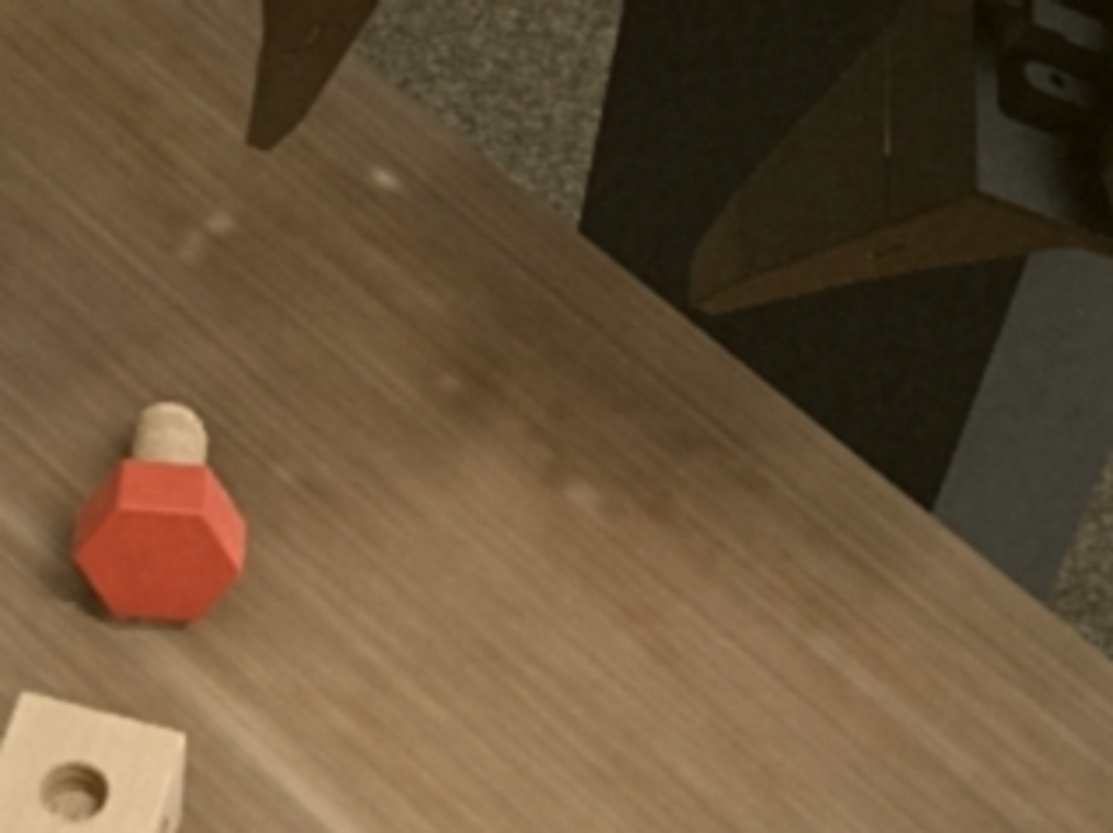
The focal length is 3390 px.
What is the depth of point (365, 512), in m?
0.570
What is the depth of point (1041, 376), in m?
1.000
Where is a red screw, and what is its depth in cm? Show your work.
Pixel: (134, 544)
Edge pixels: (113, 615), (207, 465)
Size in the image = √((207 - 113)² + (615 - 465)²) = 177 px
True size ≈ 2.9 cm
Depth = focal length × true size / size in the image = 3390 × 2.9 / 177 = 55.5 cm
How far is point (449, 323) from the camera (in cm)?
59.4
